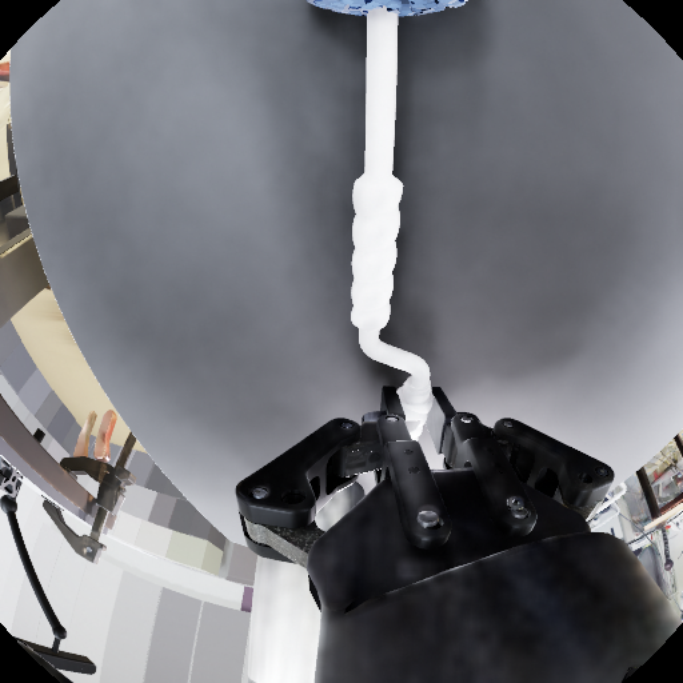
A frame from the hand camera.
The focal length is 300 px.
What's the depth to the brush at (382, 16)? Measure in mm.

45

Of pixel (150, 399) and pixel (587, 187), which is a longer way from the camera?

pixel (150, 399)

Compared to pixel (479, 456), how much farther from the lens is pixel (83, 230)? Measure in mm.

28

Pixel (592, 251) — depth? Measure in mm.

107

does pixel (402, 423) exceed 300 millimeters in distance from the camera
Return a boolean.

false

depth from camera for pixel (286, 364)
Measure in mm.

167

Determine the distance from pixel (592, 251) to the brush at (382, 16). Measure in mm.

132

